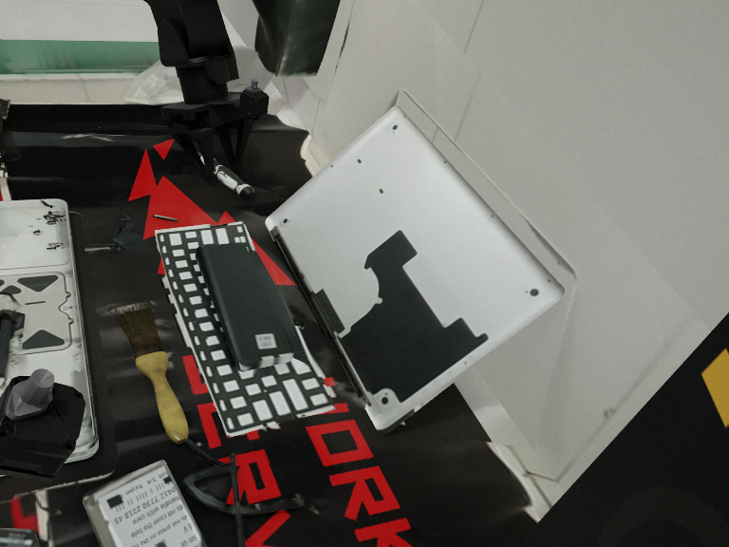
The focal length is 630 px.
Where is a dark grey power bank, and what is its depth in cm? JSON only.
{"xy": [267, 343], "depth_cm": 63.9}
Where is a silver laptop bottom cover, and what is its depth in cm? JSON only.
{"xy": [397, 280], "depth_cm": 67.3}
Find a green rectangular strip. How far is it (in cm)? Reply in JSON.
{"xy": [75, 53], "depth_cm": 97.9}
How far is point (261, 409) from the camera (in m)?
0.60
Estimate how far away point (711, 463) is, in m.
0.31
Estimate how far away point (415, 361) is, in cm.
62.6
